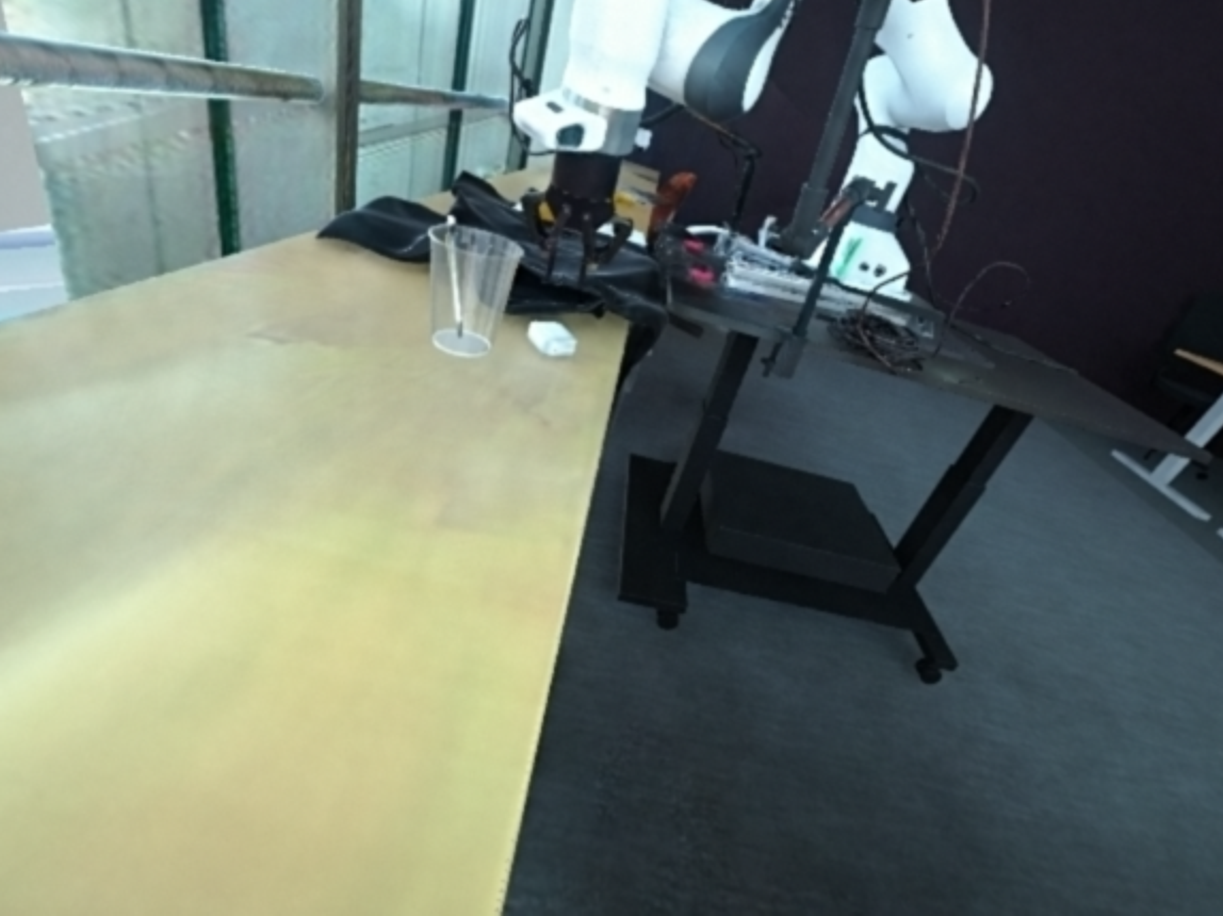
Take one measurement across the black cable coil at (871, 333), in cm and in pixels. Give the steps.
True size ≈ 14.1 cm
Opposite edges: (839, 318), (916, 356)
Apparent size = √((916 − 839)² + (356 − 318)²) = 86 px
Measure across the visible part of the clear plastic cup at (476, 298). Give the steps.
True size ≈ 13.7 cm
Opposite edges: (476, 228), (476, 357)
Apparent size = 357 − 228 = 129 px
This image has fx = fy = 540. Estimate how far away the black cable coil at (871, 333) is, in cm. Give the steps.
Distance from the camera = focal length × true size ÷ apparent size = 540 × 14.1 ÷ 86 = 88.5 cm
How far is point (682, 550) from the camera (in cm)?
130.0
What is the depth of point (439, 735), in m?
0.244
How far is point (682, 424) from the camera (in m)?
2.085
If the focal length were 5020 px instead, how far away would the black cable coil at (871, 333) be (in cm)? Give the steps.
Distance from the camera = focal length × true size ÷ apparent size = 5020 × 14.1 ÷ 86 = 823.0 cm
